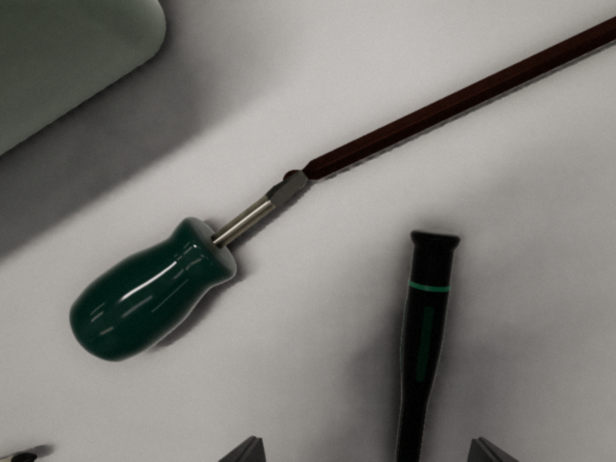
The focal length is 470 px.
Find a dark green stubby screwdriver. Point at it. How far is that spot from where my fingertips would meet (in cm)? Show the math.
Where the fingertips would meet: pixel (364, 429), depth ≈ 11.7 cm
Dark green stubby screwdriver: pixel (132, 314), depth ≈ 16.0 cm
Ahead = object depth - fingertip depth = 16.0 - 11.7 = 4.3 cm
Right of the fingertips ≈ -7.7 cm
Down from the fingertips ≈ -2.1 cm
Distance = √(ahead² + right² + down²) = √(4.3² + (-7.7)² + (-2.1)²) = 9.1 cm
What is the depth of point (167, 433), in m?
0.20
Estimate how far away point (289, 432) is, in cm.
19.5
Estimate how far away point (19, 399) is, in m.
0.20
